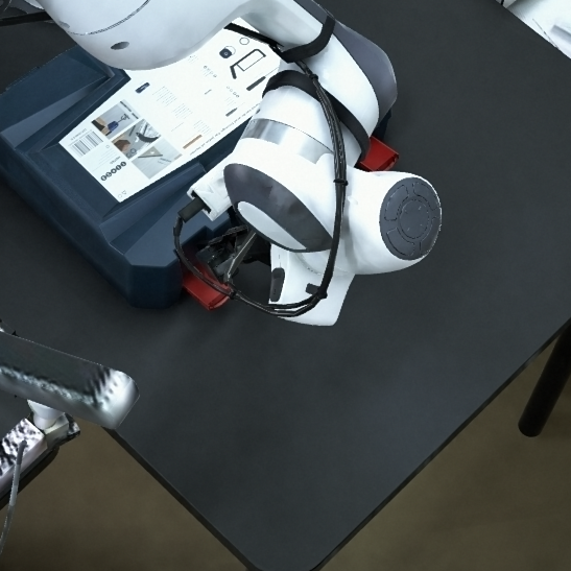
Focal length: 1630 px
Out of pixel (184, 439) and pixel (495, 56), the one further from the camera is pixel (495, 56).
Looking through the camera, pixel (144, 447) is about 1.61 metres away.
The actual distance between pixel (436, 140) and pixel (144, 447) is close to 0.49 metres.
Along the camera's viewing axis, pixel (456, 370) is 1.68 metres out.
Relative to the camera, pixel (247, 330) sits at a depth of 1.68 metres.
The z-distance from the camera to pixel (382, 164) is 1.74 metres.
